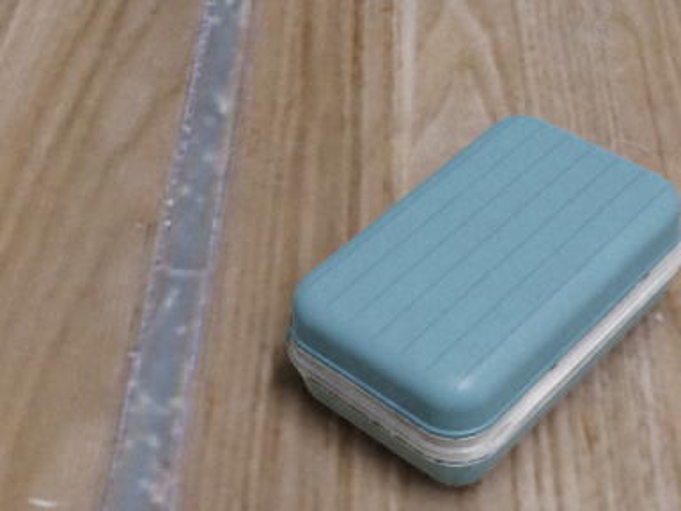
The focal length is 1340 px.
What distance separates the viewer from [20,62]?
22.39 inches

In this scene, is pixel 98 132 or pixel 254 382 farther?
pixel 98 132

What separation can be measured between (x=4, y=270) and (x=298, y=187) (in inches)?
4.35

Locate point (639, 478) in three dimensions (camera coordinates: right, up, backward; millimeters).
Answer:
(88, -65, -394)

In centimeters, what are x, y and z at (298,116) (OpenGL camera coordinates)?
(-1.6, 5.5, -52.8)

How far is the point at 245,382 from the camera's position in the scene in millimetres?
432

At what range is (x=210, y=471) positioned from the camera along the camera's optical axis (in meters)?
0.41

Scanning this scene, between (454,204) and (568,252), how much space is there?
4.0 centimetres

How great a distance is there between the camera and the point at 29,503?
0.40 m

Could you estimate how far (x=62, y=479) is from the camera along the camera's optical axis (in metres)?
0.41

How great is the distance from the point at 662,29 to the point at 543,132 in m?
0.14

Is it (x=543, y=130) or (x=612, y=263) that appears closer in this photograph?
(x=612, y=263)

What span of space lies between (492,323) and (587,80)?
18.5 centimetres

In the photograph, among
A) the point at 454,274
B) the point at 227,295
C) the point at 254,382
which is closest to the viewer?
the point at 454,274

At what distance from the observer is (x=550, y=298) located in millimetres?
383

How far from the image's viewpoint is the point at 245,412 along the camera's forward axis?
0.42 m

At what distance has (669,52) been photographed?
0.54m
